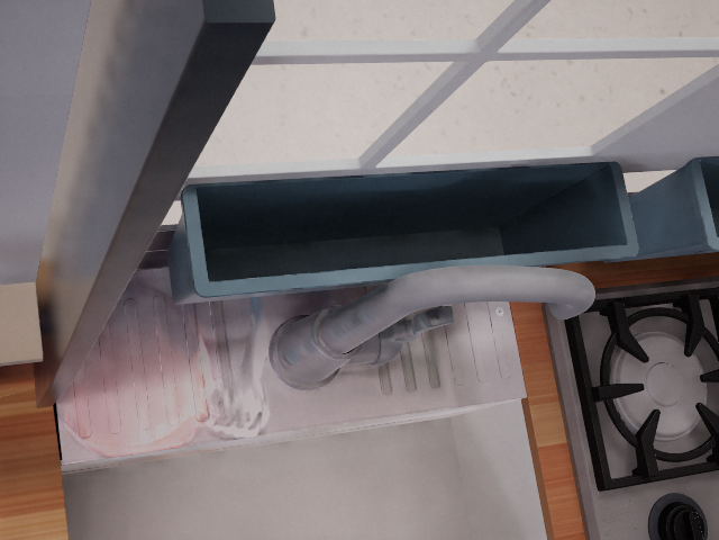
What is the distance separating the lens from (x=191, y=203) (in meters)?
0.51

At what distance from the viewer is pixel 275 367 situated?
68.6cm

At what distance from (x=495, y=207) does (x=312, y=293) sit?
5.52 inches

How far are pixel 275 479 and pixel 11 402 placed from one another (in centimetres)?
24.6

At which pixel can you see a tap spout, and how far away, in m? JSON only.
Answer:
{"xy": [488, 285], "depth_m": 0.509}

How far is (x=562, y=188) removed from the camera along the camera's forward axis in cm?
63.9

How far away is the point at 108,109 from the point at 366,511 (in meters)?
0.61

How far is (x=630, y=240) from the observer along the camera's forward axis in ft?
1.95

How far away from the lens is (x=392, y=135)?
0.49 meters

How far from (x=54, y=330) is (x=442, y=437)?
1.446 feet

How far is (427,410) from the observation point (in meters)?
0.72

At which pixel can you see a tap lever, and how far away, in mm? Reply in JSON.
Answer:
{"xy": [392, 344], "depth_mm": 662}

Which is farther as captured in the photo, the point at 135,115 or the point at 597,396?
the point at 597,396

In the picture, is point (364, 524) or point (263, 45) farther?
point (364, 524)

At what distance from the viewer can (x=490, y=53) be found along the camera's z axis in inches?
16.11

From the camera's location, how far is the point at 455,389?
0.73 m

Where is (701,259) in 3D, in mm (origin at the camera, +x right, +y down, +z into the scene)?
(268, -8, 827)

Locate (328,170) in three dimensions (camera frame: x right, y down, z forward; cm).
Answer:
(-1.6, -5.0, 53.0)

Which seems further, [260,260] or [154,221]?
[260,260]
